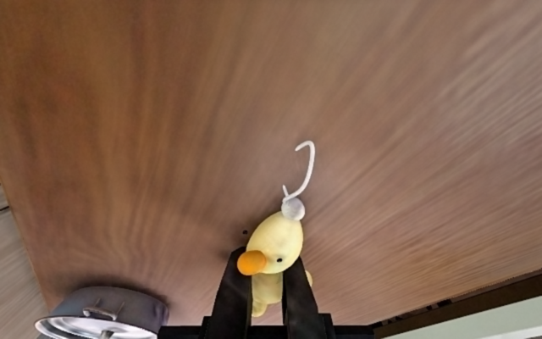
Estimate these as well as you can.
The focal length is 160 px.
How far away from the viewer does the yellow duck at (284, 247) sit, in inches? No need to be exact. It's roughly 3 inches from the lens.
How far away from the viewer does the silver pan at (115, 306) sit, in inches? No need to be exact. It's roughly 6 inches from the lens.
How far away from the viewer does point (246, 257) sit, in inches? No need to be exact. It's roughly 3 inches from the lens.
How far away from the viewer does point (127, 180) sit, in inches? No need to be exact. It's roughly 3 inches from the lens.
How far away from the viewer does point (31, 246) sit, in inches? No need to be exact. It's roughly 5 inches from the lens.
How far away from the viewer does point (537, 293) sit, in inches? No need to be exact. It's roughly 8 inches from the lens.
